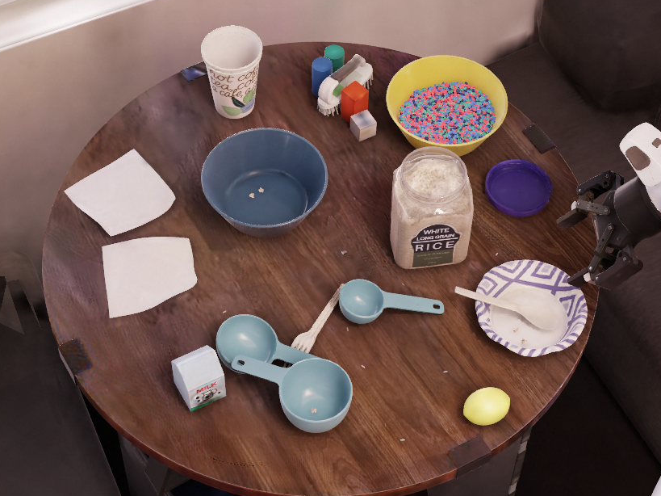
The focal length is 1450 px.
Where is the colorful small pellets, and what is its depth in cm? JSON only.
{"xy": [429, 94], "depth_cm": 215.8}
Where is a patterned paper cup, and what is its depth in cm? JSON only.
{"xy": [228, 46], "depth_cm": 213.3}
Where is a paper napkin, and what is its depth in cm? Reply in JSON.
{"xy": [131, 271], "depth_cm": 198.4}
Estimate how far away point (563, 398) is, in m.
3.068
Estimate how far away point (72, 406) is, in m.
2.605
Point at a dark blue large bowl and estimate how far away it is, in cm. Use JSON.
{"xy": [274, 212], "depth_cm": 204.6}
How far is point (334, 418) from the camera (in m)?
1.781
